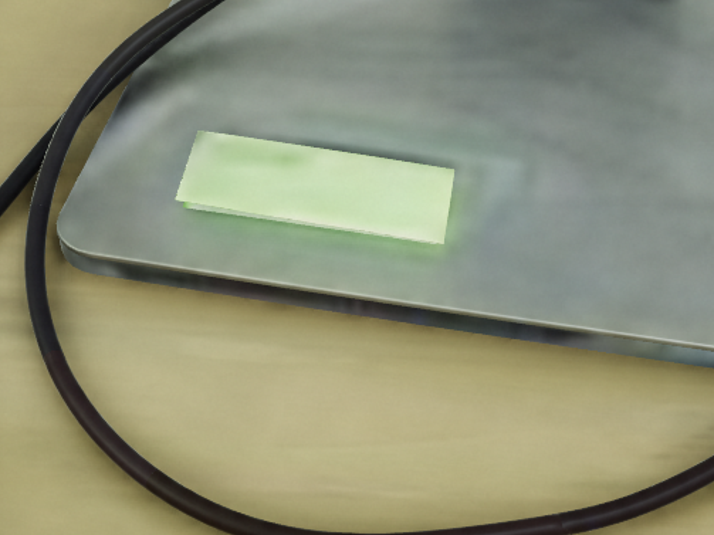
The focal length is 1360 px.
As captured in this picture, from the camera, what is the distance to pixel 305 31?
39.3 cm

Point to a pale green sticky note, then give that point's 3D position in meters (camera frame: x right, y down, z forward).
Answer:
(342, 200), at (-0.004, -0.017, 0.338)

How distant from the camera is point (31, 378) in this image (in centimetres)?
31.3

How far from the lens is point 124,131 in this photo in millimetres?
361

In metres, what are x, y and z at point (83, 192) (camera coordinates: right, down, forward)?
(-0.069, -0.019, 0.344)

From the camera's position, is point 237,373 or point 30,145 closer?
point 237,373

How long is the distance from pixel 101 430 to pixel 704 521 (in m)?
0.131

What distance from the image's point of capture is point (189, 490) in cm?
28.5

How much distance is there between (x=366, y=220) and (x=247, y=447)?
6.6 cm

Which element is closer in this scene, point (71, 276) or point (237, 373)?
point (237, 373)

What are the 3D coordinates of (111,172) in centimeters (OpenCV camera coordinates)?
(-6.3, -2.4, 35.0)

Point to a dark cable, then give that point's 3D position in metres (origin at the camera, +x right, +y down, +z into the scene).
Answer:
[111,70], at (-0.065, -0.052, 0.361)

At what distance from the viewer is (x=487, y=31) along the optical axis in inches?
15.54

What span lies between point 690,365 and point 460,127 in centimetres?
9.1

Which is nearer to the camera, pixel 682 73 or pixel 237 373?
pixel 237 373

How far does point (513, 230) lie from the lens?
0.337 m

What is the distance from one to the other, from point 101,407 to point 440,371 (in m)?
0.078

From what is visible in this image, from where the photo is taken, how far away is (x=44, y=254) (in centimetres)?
33.3

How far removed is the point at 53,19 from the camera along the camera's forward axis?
1.344 ft
